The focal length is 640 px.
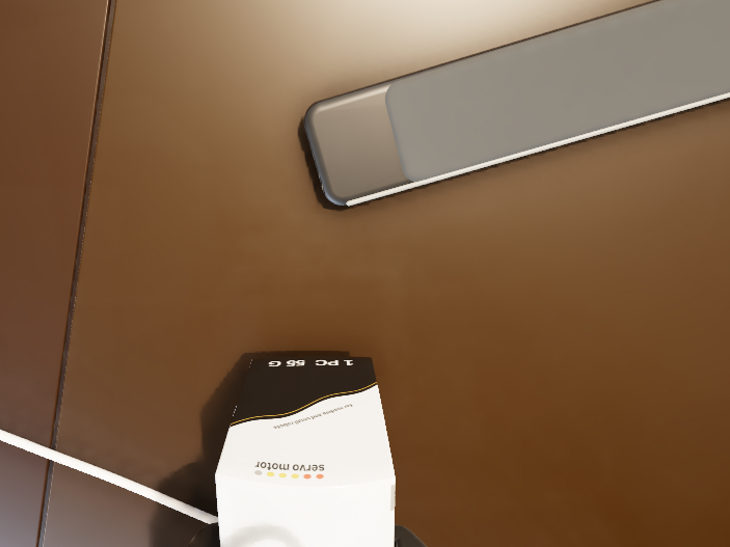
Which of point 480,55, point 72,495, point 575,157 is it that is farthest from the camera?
point 72,495

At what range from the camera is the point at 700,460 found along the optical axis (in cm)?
23.5

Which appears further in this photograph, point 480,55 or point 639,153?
point 639,153

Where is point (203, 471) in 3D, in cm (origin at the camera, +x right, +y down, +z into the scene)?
(-5.7, 7.0, 22.3)

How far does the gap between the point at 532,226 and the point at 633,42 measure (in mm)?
59

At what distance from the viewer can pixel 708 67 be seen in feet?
0.599

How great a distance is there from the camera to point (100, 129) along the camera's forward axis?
0.187 meters

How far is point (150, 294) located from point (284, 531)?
0.100m

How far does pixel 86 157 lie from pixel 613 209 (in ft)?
0.536

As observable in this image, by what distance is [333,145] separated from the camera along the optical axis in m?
0.182

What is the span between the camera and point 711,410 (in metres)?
0.229

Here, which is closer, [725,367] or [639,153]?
[639,153]

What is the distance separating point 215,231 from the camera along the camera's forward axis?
7.81 inches

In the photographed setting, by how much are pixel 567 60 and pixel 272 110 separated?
84mm

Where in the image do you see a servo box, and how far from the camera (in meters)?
(305, 412), 0.155 meters

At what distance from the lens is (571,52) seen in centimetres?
17.9

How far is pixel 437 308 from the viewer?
211mm

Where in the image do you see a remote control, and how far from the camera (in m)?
(632, 70), 0.181 m

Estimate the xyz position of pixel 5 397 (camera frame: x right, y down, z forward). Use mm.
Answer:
(-122, 42, 210)
